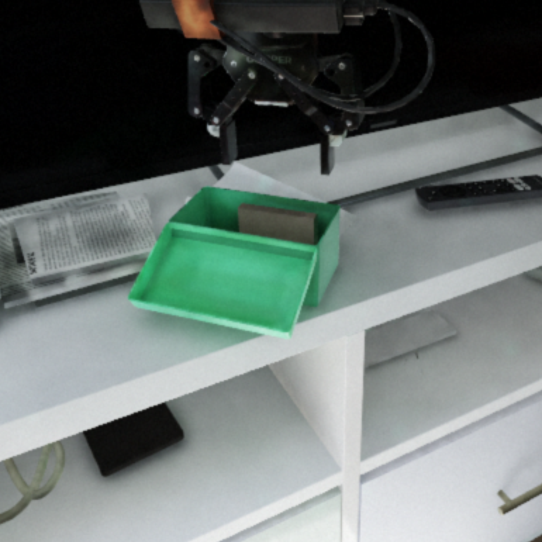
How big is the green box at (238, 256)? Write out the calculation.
Actual size ≈ 15.7 cm
Endpoints: (157, 239), (332, 276)
Size in pixels = √((332 − 157)² + (276 − 239)²) = 179 px
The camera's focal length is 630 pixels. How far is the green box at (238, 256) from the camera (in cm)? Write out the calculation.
Distance = focal length × actual size / size in pixels = 630 × 15.7 / 179 = 55.3 cm
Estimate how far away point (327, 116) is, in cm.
52.1
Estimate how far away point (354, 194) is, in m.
0.744
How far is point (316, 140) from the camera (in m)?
0.780
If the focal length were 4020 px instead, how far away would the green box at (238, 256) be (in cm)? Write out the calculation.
Distance = focal length × actual size / size in pixels = 4020 × 15.7 / 179 = 352.6 cm
